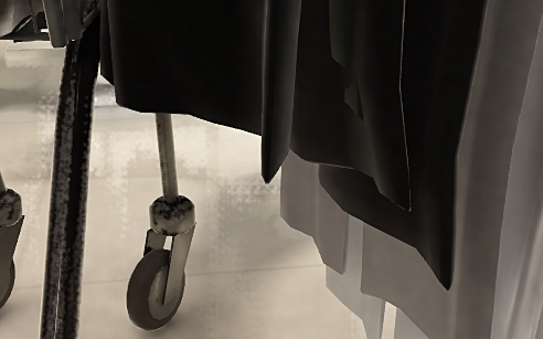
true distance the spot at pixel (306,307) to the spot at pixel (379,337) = 45 centimeters
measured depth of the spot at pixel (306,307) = 114 centimeters
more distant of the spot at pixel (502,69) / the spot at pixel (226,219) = The spot at pixel (226,219)
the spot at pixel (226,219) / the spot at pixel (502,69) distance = 103 centimeters
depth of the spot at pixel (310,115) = 49 centimeters
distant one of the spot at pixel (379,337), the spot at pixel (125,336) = The spot at pixel (125,336)
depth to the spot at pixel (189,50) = 45 centimeters
